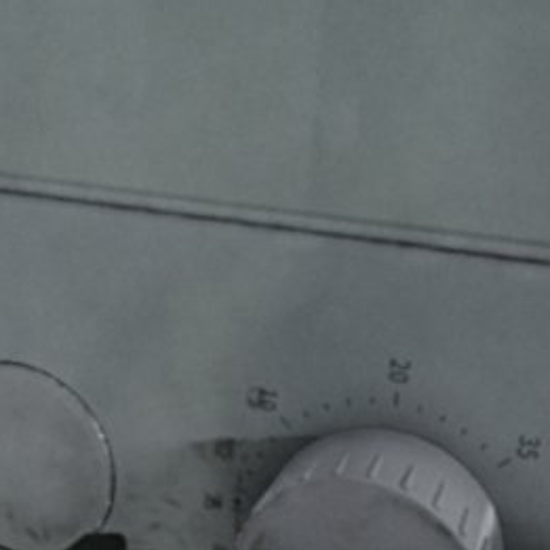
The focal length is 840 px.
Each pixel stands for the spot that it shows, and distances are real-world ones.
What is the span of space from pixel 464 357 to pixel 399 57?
0.141 ft

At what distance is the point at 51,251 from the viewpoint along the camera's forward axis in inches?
5.49

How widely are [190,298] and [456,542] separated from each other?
0.179 ft

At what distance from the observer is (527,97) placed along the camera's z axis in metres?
0.111

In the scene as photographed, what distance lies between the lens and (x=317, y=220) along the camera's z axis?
12.4 centimetres

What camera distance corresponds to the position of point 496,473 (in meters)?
0.122

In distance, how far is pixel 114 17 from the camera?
0.128 m

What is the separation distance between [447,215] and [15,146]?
69mm

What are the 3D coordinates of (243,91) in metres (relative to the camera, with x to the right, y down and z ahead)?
(-0.004, -0.026, 0.124)

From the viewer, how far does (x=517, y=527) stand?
0.403 feet

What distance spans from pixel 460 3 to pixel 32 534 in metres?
0.114

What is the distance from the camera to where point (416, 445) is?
0.122 m

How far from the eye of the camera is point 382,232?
12.1cm

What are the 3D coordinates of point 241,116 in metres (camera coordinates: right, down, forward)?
(-0.005, -0.023, 0.125)

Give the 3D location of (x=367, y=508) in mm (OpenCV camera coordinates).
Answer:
(13, 31, 111)

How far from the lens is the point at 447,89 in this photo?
11.4 cm

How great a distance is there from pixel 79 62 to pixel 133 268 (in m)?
0.032
